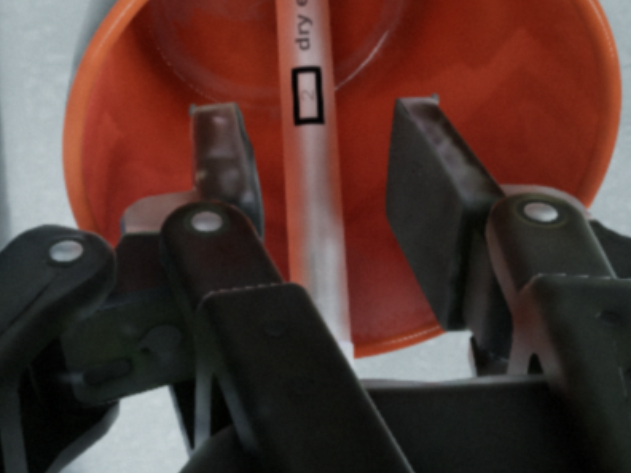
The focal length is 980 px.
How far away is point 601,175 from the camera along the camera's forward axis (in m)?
0.17

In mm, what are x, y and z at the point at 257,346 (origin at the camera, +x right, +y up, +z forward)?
(-6, -11, 98)

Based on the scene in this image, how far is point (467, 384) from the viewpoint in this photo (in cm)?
10.7

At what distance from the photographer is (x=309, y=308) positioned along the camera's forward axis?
0.343ft

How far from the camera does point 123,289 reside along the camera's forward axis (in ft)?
0.40

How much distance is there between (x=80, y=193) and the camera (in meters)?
0.15

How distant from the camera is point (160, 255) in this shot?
0.13 meters

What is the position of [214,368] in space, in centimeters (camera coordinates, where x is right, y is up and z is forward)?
(-1.1, -1.4, 10.3)

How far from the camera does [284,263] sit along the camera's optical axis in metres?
0.20

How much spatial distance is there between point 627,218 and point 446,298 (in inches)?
6.13

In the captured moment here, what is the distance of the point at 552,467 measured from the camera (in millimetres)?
97

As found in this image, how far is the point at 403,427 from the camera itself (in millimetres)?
100

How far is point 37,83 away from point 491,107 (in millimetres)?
109

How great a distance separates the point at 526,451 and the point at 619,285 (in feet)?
0.08

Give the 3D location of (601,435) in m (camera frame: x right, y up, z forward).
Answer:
(0.024, -0.017, 0.092)

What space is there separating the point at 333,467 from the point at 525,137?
0.11 m
